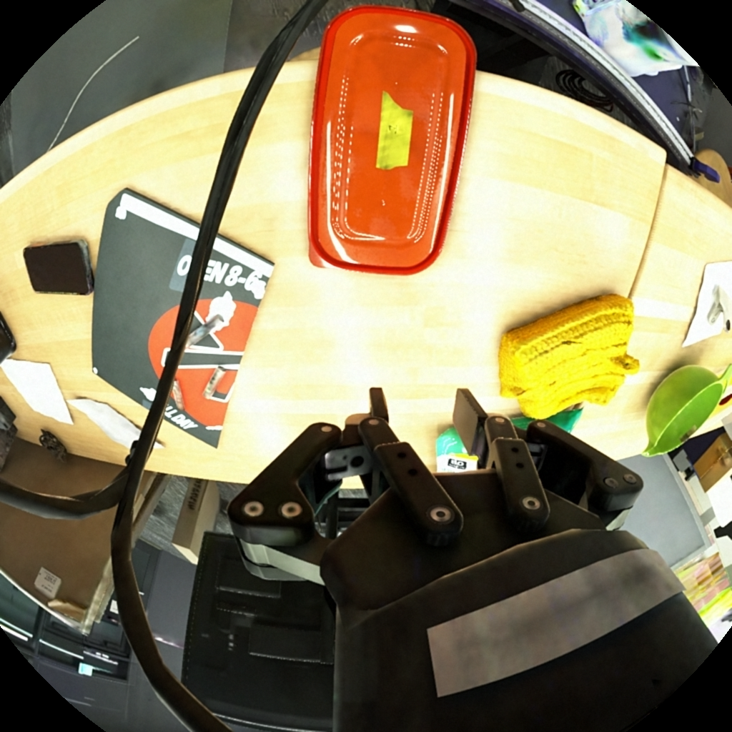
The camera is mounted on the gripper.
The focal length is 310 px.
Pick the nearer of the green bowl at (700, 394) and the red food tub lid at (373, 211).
the red food tub lid
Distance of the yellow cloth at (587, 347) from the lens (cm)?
28.0 centimeters
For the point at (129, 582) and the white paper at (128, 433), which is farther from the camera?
the white paper at (128, 433)
